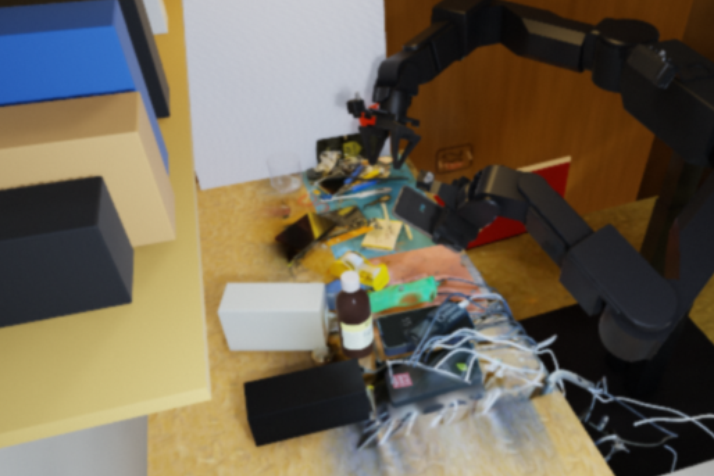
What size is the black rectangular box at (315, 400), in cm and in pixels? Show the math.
True size ≈ 16.9 cm
Opposite edges: (247, 415), (366, 389)
Apparent size = √((366 − 247)² + (415 − 389)²) = 122 px
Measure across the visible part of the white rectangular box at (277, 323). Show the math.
True size ≈ 11.7 cm
Opposite edges: (277, 283), (277, 351)
Apparent size = 351 − 283 = 68 px
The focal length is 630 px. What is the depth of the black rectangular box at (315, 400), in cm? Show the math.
Distance = focal length × true size / apparent size = 630 × 16.9 / 122 = 87.3 cm
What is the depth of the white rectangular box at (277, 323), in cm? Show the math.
Distance = focal length × true size / apparent size = 630 × 11.7 / 68 = 108.4 cm
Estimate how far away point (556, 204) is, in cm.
96.3
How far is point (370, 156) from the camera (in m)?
1.290
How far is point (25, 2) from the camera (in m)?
0.652
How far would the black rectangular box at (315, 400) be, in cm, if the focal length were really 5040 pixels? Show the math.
Distance = focal length × true size / apparent size = 5040 × 16.9 / 122 = 698.2 cm
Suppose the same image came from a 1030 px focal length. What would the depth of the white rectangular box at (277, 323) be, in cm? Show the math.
Distance = focal length × true size / apparent size = 1030 × 11.7 / 68 = 177.2 cm
